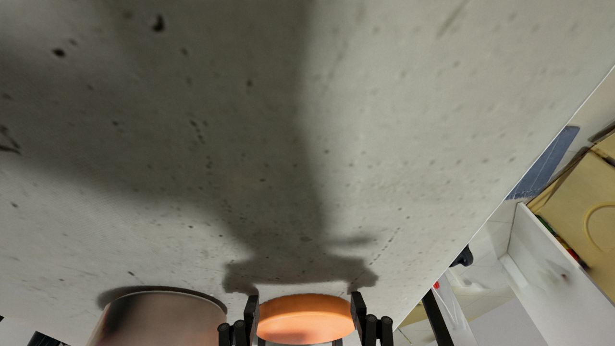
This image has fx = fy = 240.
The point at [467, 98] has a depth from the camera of 3.4 in.
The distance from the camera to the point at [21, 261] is 5.7 in.
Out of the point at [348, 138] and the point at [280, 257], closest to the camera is the point at [348, 138].
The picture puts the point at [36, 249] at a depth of 5.4 in.
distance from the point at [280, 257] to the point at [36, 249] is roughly 5.4 in
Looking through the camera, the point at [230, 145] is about 3.7 in away.
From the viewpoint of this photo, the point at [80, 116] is 3.3 in away.
